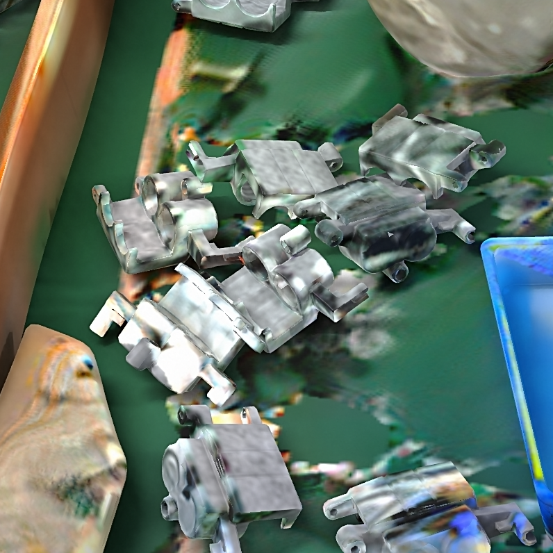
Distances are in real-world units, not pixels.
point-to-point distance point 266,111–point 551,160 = 216 mm.
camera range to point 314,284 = 1047 mm.
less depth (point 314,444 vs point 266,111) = Point 314,444.
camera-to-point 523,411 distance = 930 mm.
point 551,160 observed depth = 1137 mm.
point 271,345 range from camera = 1048 mm.
